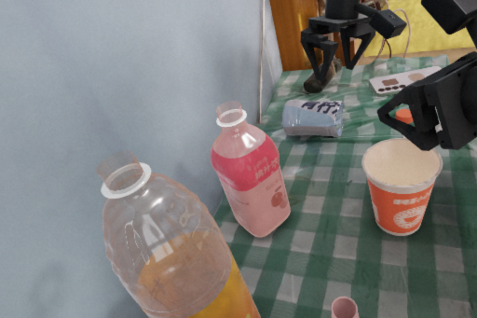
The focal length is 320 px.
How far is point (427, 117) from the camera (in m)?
0.306
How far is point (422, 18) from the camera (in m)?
1.058
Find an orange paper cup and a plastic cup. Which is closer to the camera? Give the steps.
Orange paper cup: at (394, 178), depth ≈ 46.2 cm
Plastic cup: at (316, 122), depth ≈ 61.2 cm
Comparison: 46.2 < 61.2
Closer: orange paper cup
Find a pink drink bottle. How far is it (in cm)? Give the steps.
Position in the image: (250, 188)
Edge pixels: (219, 180), (278, 154)
Size in pixels = √((278 − 219)² + (180 − 154)²) = 64 px
True size ≈ 9.1 cm
Depth = focal length × true size / size in pixels = 320 × 9.1 / 64 = 45.5 cm
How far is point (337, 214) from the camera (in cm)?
49.1
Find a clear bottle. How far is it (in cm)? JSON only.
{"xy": [194, 251], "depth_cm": 22.9}
